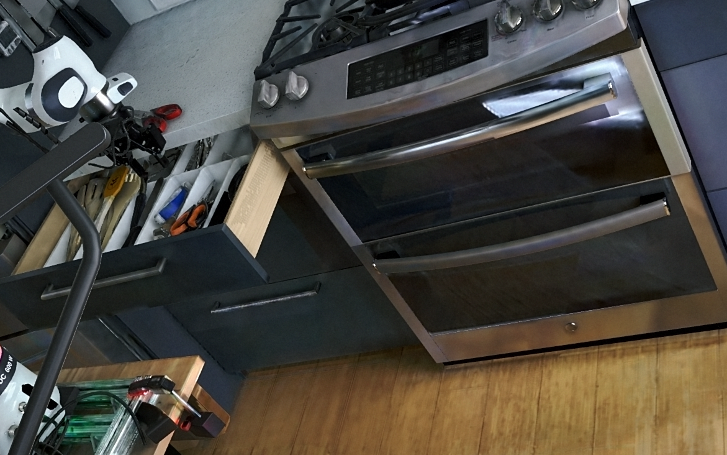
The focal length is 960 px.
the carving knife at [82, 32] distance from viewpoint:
2.52 m.
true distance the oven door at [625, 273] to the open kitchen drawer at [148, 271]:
1.00 m.
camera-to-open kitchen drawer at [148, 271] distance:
1.88 m.
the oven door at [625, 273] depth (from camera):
2.05 m.
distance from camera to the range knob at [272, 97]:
1.90 m.
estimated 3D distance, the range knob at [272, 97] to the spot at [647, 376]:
1.04 m.
